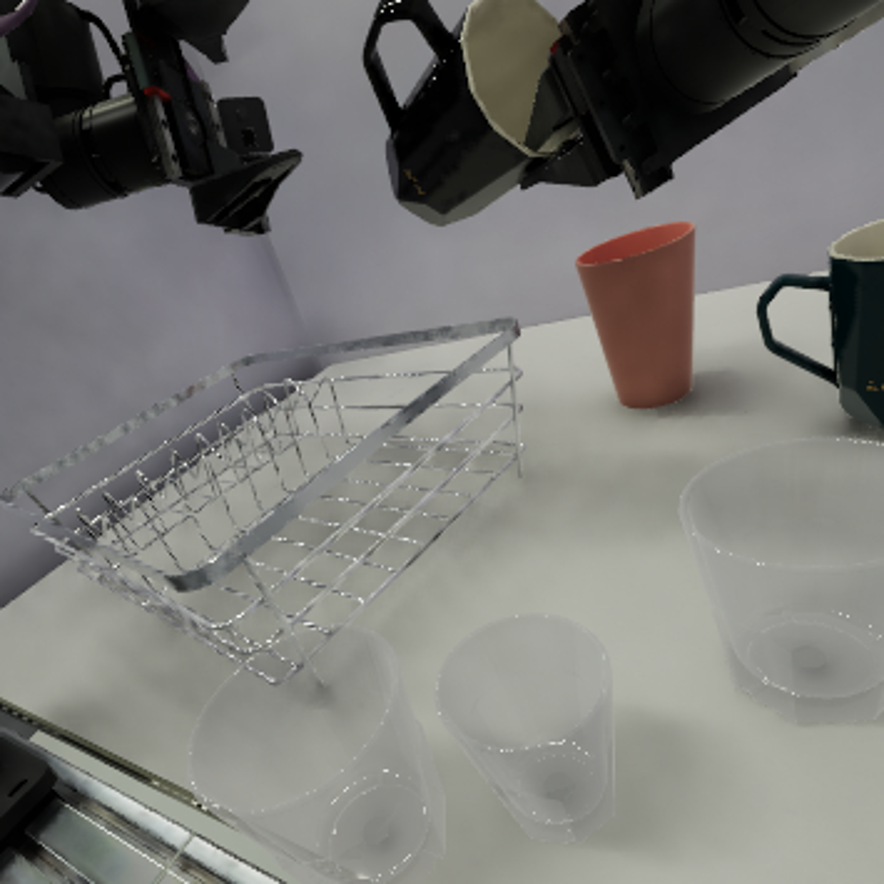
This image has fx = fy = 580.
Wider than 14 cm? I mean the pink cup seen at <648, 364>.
nope

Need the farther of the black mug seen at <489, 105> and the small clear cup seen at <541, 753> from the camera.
the black mug

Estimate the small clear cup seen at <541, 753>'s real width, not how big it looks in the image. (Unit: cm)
~5.8 cm

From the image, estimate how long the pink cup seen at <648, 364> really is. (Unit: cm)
~14.5 cm

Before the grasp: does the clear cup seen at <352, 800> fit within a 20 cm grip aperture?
yep

